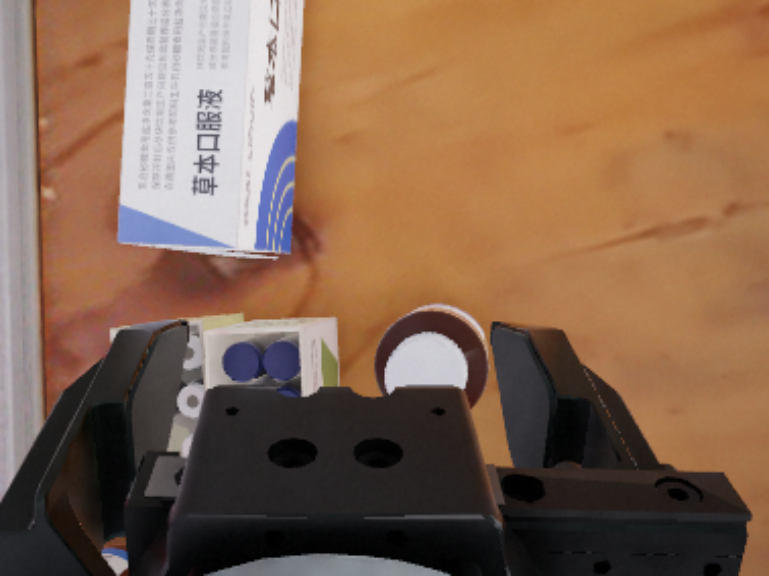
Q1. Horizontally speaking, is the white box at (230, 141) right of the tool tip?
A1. No.

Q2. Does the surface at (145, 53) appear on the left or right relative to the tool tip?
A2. Left.

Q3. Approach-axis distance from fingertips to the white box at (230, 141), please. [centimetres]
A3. 13.0 cm.

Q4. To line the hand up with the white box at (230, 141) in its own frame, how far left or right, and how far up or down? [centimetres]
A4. Left 3.8 cm; up 1.0 cm.

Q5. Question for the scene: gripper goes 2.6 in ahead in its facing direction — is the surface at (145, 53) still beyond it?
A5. Yes.

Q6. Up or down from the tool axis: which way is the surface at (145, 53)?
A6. Up.

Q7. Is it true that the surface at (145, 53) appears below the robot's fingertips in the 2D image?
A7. No.

